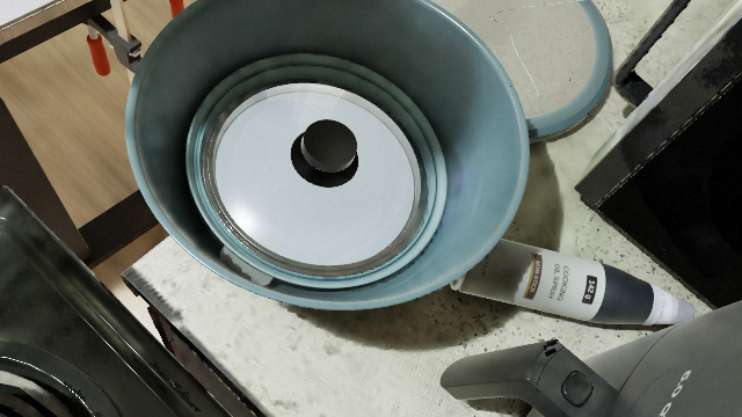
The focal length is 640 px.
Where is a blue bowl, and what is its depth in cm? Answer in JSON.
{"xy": [376, 37], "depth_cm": 57.5}
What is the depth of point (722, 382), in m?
0.285
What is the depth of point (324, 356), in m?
0.516
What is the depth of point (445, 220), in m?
0.540
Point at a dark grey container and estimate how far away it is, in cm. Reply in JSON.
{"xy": [539, 367], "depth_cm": 37.5}
